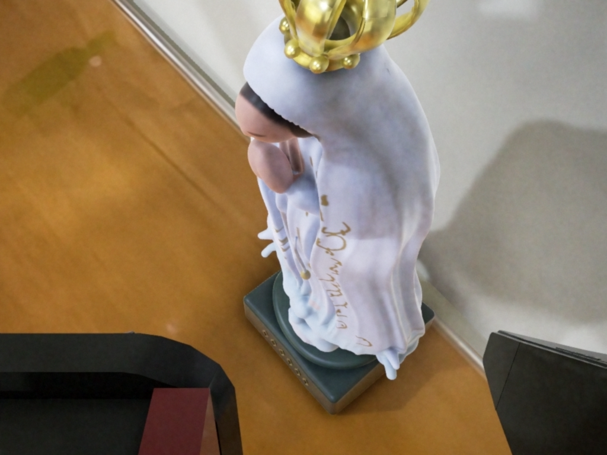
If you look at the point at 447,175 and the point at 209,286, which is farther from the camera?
the point at 209,286

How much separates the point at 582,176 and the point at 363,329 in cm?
10.6

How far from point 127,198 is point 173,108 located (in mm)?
75

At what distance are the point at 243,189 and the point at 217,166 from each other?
0.03 metres

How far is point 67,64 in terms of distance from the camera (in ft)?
1.48

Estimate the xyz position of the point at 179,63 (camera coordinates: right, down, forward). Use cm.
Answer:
(-9.3, -12.3, 44.6)

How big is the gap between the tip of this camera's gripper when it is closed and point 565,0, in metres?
0.10

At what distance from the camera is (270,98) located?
106 mm

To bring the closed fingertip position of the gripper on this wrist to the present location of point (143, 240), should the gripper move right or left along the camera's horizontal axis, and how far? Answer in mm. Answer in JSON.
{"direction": "left", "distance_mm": 108}

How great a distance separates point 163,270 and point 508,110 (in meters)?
0.25

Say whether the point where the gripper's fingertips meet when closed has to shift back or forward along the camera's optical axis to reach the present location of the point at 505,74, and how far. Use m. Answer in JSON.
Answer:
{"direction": "forward", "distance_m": 0.045}

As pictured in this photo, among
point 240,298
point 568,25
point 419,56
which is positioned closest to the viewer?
point 568,25

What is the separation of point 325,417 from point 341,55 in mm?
285

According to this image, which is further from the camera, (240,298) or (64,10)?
(64,10)

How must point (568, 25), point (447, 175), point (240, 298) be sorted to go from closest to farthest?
point (568, 25) < point (447, 175) < point (240, 298)

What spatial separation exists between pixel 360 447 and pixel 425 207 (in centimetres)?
22.1

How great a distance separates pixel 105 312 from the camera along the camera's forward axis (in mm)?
375

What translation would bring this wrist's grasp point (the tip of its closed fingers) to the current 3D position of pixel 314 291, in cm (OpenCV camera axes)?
(0.2, 0.5, 12.6)

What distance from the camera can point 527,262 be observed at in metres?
0.26

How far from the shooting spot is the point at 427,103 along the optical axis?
0.786 feet

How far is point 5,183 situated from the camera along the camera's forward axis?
413 mm

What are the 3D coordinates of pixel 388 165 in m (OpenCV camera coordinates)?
(0.019, -0.014, 0.132)

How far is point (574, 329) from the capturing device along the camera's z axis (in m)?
0.26

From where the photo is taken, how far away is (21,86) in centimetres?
44.4

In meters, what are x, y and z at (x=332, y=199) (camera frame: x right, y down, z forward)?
(0.007, -0.007, 0.145)

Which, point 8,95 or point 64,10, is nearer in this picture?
point 8,95

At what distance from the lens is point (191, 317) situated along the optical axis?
0.37 metres
